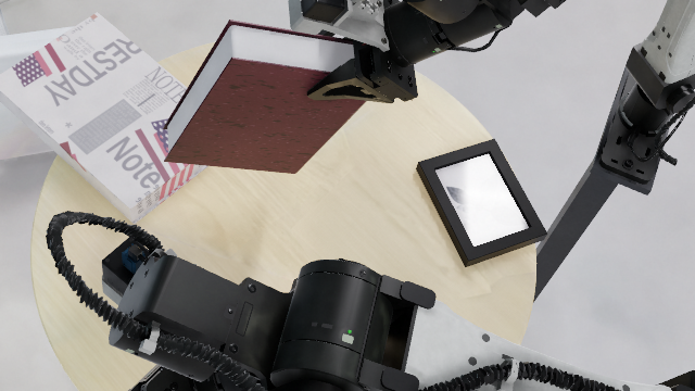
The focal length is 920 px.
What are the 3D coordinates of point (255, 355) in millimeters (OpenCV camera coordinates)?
(-52, 90, 520)

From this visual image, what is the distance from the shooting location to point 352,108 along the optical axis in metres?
0.930

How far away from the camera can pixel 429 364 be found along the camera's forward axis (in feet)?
1.627

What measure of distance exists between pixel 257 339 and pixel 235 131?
458 millimetres

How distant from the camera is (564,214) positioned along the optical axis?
1451mm

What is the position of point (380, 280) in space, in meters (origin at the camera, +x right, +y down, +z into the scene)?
(0.018, 0.047, 0.509)

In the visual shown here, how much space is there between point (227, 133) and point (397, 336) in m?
0.484

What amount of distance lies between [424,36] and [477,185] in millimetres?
394

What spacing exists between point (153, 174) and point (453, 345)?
2.181 feet

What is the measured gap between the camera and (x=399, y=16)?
2.687 ft

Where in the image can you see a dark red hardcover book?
[256, 86]

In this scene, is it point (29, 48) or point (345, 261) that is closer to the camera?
point (345, 261)

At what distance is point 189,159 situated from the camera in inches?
39.42

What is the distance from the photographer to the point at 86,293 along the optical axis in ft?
1.624

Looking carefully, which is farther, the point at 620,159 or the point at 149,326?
the point at 620,159

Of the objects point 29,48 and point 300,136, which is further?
point 29,48

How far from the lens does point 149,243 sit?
0.601 metres

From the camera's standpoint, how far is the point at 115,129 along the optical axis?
44.10 inches

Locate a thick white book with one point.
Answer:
(125, 152)
